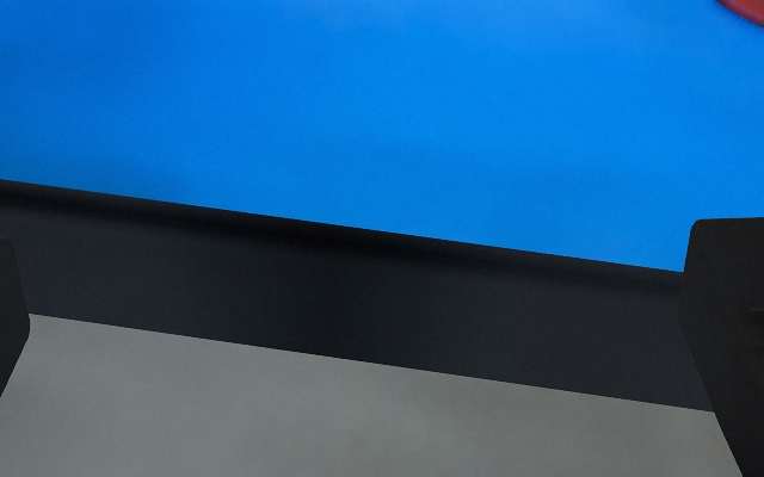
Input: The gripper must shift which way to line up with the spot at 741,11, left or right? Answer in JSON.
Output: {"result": "right"}
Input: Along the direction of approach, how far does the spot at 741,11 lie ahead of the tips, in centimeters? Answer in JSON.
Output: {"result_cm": 17.1}
